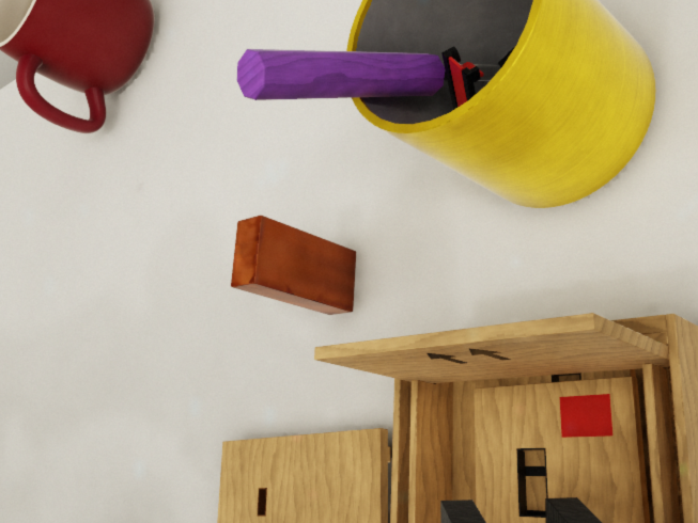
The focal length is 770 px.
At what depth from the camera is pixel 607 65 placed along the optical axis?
0.799 feet

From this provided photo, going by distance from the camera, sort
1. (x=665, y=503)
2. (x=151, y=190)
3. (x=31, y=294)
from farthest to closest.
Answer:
(x=31, y=294) > (x=151, y=190) > (x=665, y=503)

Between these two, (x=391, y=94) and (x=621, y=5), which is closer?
(x=391, y=94)

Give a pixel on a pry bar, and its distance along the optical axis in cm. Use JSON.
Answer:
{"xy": [414, 78], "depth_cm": 25.7}

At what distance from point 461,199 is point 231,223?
0.151 m

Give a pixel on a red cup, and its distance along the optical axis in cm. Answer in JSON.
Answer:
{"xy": [75, 11], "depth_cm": 49.1}

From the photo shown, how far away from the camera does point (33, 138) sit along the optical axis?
2.100 feet

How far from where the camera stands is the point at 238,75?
0.225 metres

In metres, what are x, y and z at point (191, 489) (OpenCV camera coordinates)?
(-0.078, 0.113, 0.388)

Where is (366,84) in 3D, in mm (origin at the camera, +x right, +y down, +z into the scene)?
(5, -56, 244)

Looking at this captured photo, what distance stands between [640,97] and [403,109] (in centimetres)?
8.1

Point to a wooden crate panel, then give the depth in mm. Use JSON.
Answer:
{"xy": [537, 347], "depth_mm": 201}

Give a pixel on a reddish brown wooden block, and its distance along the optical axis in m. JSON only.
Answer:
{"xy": [257, 268], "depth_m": 0.304}

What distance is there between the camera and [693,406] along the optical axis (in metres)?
0.208

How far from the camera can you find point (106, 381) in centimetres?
46.7

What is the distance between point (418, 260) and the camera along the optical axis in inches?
12.85

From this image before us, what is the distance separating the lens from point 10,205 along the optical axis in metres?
0.637

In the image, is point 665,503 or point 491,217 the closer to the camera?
point 665,503

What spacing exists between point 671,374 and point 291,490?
0.580 feet

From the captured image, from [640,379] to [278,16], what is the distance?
0.302 metres

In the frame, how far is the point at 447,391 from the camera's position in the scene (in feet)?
0.900
